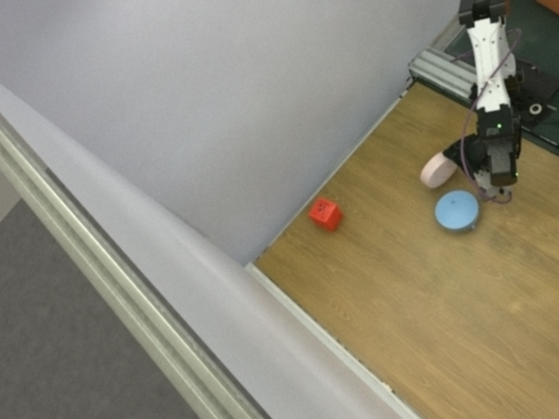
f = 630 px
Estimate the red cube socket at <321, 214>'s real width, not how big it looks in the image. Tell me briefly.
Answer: That'd be about 0.08 metres.
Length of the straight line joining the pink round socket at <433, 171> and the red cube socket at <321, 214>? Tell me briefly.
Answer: About 0.32 metres apart.
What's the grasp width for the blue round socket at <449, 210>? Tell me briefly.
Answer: Close to 0.11 metres.
